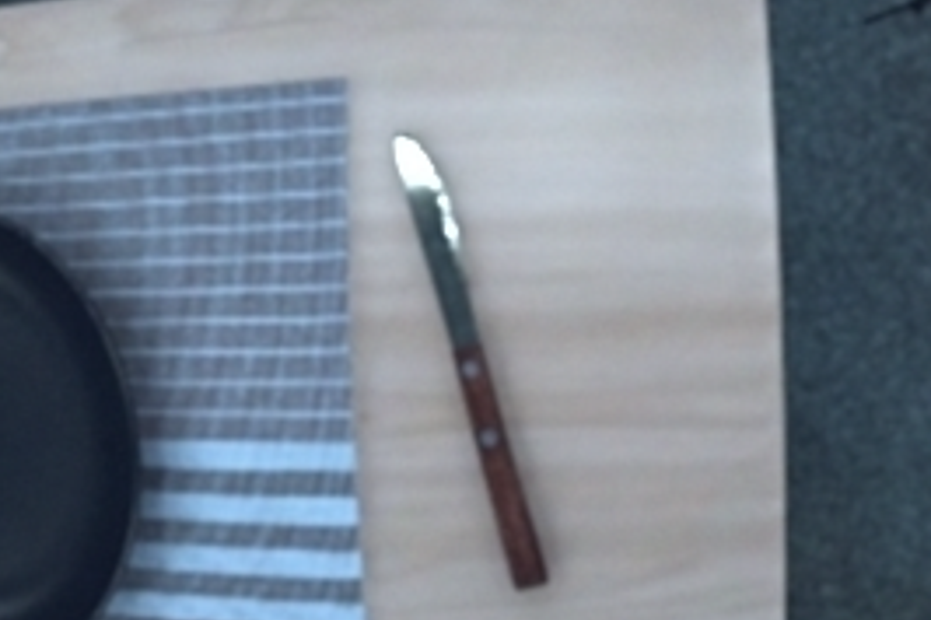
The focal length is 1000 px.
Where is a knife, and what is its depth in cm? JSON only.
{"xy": [432, 229], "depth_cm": 38.8}
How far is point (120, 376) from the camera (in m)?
0.361
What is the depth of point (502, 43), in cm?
39.7
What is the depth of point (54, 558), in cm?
37.5
